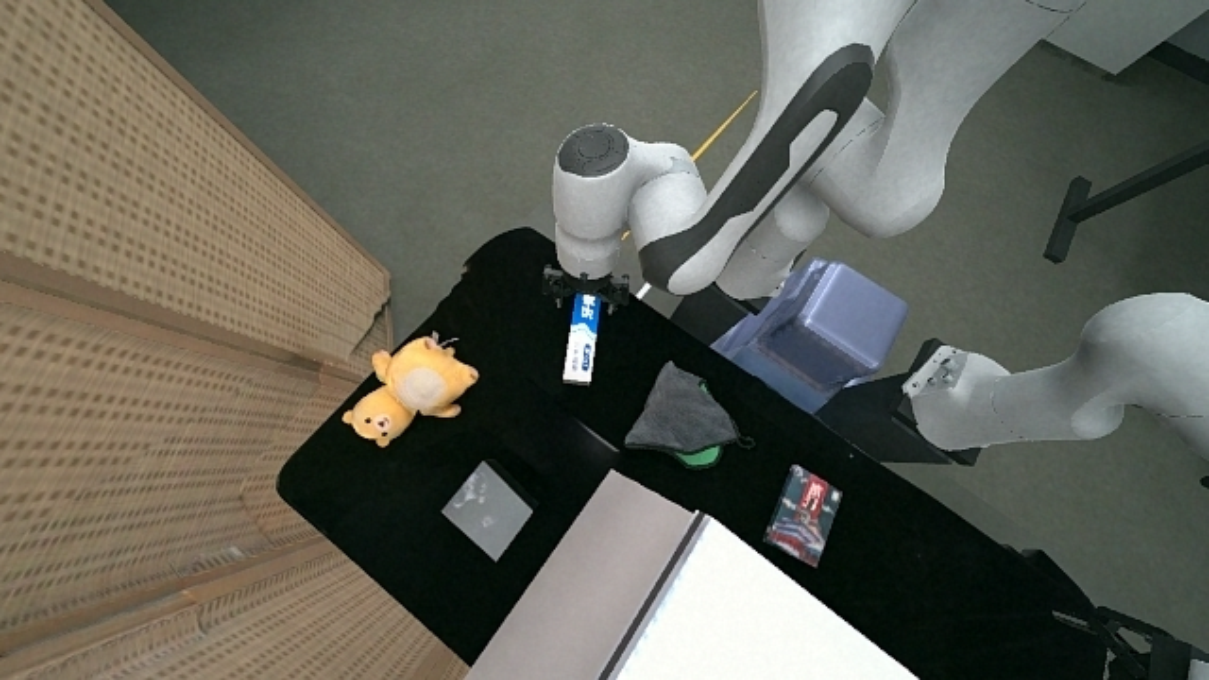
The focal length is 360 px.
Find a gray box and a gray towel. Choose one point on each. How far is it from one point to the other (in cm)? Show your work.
Gray box: pixel (476, 507), depth ≈ 57.6 cm
Gray towel: pixel (688, 403), depth ≈ 71.0 cm
Offset in the image plane ≈ 39.3 cm
Depth offset = 71.0 − 57.6 = 13.4 cm
Distance = √(offset in the image plane² + depth offset²) = √(39.3² + 13.4²) = 41.5 cm
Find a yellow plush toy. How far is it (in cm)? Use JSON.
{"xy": [433, 376], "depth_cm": 62.0}
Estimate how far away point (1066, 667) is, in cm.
64.4
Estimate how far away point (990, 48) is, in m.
0.328
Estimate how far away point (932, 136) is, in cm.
39.6
